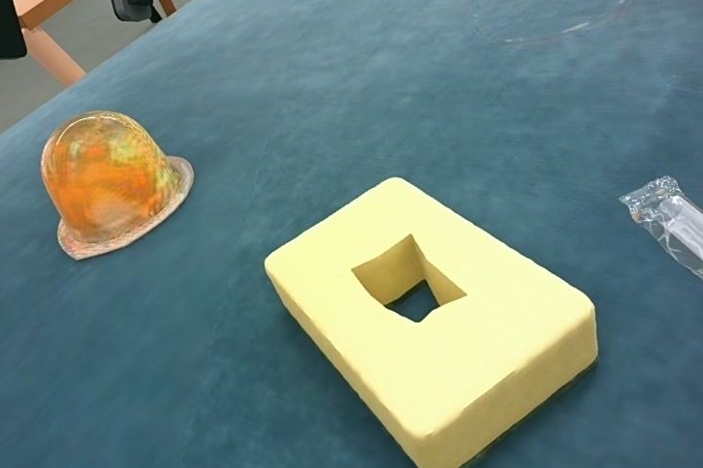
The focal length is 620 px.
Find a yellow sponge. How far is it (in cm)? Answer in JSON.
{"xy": [430, 390], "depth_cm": 18.3}
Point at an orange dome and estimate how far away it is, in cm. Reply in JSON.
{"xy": [87, 176], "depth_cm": 33.8}
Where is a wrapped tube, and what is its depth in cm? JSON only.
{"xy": [671, 226], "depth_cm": 22.3}
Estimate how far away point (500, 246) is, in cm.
21.7
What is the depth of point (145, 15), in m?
0.322
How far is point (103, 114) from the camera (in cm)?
35.5
